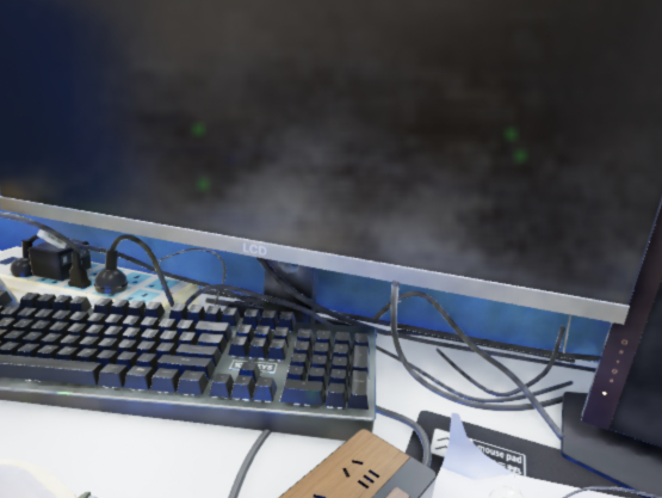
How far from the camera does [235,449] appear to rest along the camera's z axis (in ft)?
1.214

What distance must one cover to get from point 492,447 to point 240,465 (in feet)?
0.707

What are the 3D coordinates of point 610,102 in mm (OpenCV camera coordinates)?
(190, -99, 315)

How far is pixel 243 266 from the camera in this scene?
62.7cm

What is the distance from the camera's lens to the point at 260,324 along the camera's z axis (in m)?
0.480

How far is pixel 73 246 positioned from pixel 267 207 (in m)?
0.283

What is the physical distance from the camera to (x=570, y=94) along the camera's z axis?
32.0 cm

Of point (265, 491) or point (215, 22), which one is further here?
point (215, 22)

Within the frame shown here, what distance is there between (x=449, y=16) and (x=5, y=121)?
44.2 cm

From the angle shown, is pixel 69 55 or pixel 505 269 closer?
pixel 505 269

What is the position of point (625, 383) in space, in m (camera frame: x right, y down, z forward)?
(0.244, 0.112, 0.377)

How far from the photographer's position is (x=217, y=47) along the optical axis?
0.383 meters

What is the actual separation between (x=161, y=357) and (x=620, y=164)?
0.401 metres

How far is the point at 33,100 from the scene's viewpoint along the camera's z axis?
45.1cm

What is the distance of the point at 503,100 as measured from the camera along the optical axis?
333mm

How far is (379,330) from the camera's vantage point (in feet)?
1.814

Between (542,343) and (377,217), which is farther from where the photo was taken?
(542,343)
